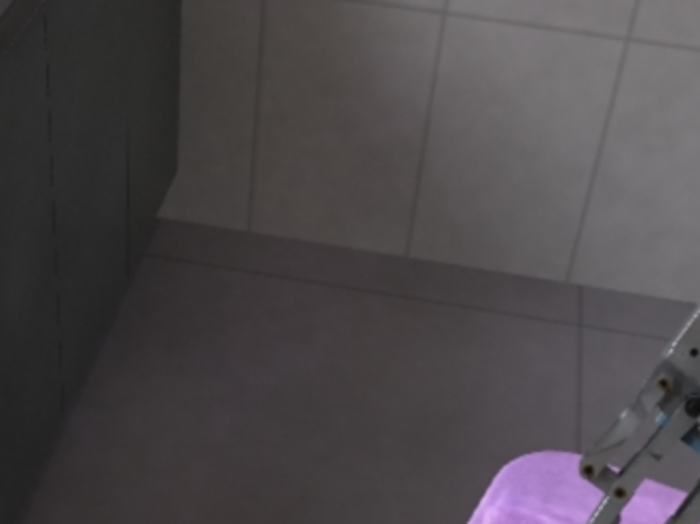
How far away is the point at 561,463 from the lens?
104.2cm

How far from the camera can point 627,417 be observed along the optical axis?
25.95 inches

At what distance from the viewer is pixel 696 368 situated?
64.8 centimetres

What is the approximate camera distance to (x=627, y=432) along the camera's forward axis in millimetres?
658

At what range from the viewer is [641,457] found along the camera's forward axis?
655 millimetres
